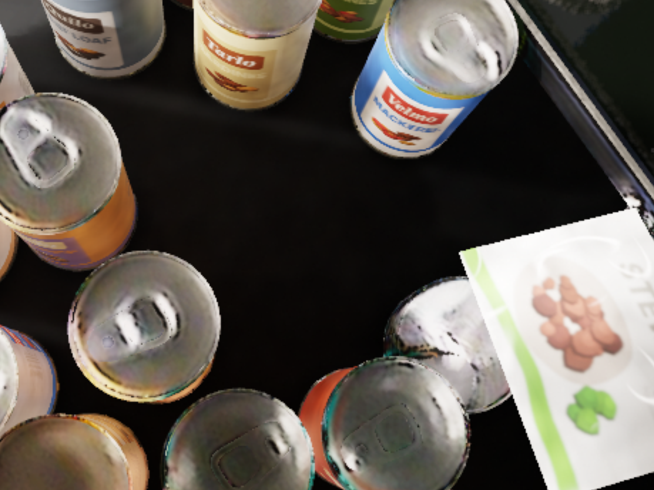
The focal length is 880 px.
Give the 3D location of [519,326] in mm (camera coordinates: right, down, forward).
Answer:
(73, 31, 343)

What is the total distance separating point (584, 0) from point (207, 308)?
17.7 cm

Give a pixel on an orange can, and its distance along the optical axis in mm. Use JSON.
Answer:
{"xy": [27, 146], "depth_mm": 317}

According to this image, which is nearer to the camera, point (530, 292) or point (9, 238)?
point (530, 292)

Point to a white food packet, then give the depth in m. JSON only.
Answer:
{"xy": [604, 358], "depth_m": 0.330}

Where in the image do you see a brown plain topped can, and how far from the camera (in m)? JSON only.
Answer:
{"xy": [70, 465], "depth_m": 0.301}

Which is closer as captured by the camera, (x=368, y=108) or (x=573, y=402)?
(x=573, y=402)

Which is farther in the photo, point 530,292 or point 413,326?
point 413,326

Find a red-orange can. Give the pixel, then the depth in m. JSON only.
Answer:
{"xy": [401, 429], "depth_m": 0.318}

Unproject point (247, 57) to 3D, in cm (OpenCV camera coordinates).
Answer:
(-3.3, -7.7, 35.8)

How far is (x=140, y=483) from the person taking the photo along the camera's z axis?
0.345 m

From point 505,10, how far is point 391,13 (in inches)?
1.83

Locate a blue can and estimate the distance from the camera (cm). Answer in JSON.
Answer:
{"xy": [412, 71], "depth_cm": 34.4}

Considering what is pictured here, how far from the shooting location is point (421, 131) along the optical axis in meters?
0.386

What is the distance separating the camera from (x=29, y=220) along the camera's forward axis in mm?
313

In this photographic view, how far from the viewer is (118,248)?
0.393 metres

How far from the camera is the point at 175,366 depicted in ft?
1.022

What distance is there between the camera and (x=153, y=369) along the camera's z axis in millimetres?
310

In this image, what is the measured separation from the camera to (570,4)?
33.2 cm

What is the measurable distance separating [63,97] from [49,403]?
133mm

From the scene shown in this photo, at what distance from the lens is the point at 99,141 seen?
1.056ft

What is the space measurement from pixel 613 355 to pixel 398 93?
0.426ft
